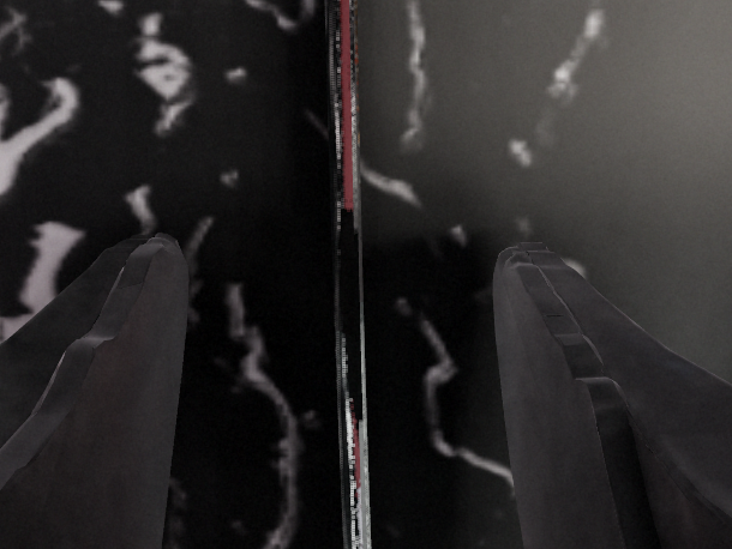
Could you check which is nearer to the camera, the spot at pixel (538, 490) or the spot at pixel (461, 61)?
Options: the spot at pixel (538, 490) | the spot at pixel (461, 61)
the spot at pixel (538, 490)
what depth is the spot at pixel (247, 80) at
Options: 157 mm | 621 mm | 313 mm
157 mm
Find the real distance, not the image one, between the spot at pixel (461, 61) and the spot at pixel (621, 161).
23 mm
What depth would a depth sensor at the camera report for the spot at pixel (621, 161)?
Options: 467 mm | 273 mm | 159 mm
159 mm
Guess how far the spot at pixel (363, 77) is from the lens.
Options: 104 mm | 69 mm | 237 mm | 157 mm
157 mm
